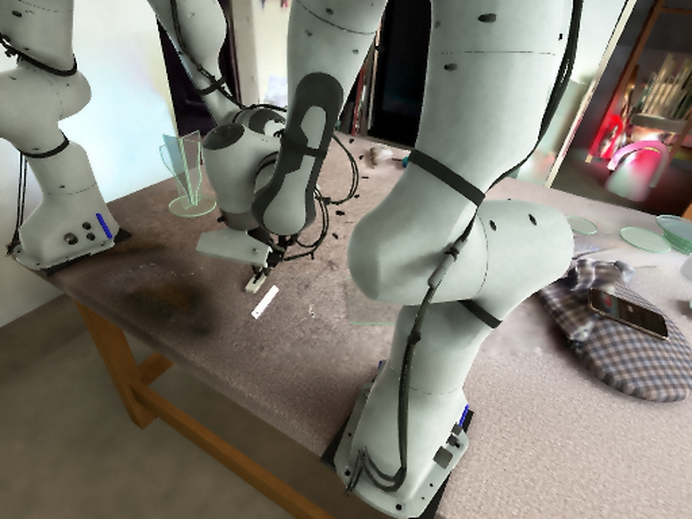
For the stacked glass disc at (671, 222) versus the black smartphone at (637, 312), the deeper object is the stacked glass disc.
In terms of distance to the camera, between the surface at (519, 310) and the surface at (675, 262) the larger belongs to the surface at (675, 262).
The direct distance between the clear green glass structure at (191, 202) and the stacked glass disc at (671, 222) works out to 143 centimeters.
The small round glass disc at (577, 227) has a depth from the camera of 117 centimeters.
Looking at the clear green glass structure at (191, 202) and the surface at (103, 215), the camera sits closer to the surface at (103, 215).
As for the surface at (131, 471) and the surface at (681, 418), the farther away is the surface at (131, 471).
